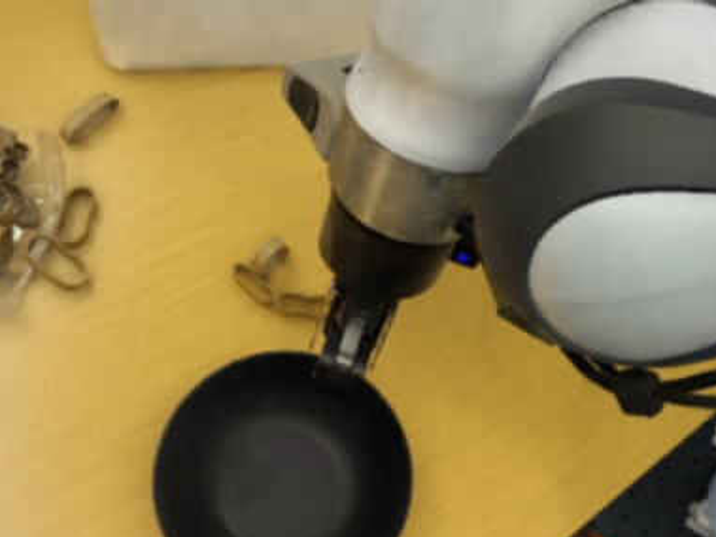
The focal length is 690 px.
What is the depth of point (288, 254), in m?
0.593
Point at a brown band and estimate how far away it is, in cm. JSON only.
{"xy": [272, 259], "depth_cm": 60.0}
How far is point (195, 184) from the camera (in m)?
0.620
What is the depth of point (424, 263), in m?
0.365
